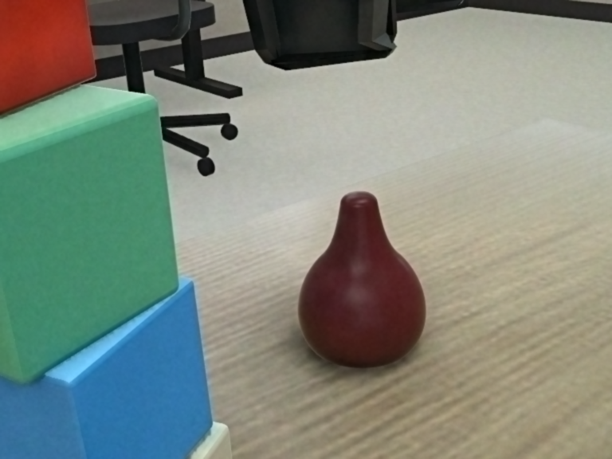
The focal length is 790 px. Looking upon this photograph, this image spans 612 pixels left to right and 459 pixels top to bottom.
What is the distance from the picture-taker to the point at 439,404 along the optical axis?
0.180 m

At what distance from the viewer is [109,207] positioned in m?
0.100

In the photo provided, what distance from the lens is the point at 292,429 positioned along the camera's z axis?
17.5cm

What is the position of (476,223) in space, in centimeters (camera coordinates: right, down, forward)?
(5.8, -0.2, 27.1)

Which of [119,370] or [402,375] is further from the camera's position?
[402,375]

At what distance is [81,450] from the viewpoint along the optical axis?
3.92 inches

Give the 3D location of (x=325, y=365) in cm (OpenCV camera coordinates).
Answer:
(0.5, 3.4, 19.7)

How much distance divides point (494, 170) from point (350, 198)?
0.144 m

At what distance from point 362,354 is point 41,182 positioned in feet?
0.376

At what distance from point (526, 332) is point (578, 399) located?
30 millimetres

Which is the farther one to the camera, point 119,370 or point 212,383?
point 212,383

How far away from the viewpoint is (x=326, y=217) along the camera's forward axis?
0.924 feet

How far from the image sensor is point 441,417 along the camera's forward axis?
0.577 ft

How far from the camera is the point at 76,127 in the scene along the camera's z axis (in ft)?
0.307

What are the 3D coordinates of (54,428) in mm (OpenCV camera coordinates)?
(-32, 25, 100)

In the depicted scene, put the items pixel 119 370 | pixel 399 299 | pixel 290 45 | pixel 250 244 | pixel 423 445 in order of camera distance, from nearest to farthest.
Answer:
1. pixel 119 370
2. pixel 290 45
3. pixel 423 445
4. pixel 399 299
5. pixel 250 244

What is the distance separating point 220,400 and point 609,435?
0.283 ft

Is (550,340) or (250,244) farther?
(250,244)

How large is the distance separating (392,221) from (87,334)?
18.5cm

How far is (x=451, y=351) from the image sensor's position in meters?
0.200

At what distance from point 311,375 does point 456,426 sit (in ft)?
0.125

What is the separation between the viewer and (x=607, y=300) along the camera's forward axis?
0.718ft

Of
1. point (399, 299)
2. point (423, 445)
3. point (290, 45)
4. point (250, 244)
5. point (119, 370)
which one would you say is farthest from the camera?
point (250, 244)
